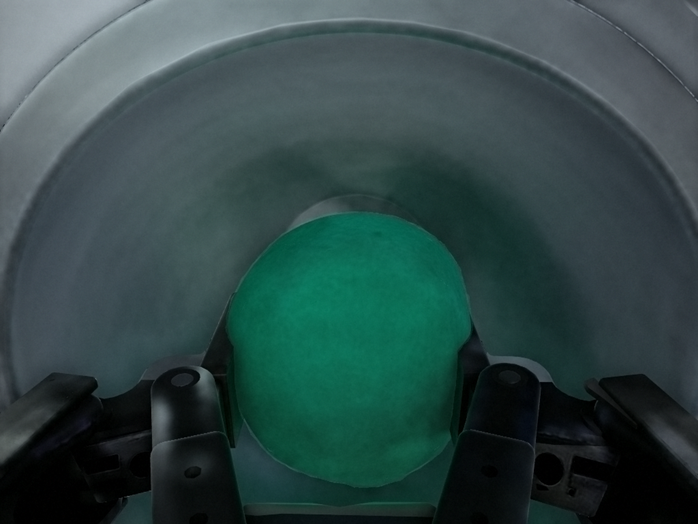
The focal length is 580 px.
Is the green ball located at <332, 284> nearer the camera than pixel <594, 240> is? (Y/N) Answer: Y
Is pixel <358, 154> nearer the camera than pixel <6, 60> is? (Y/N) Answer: N
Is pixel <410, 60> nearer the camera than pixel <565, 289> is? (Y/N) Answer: Y
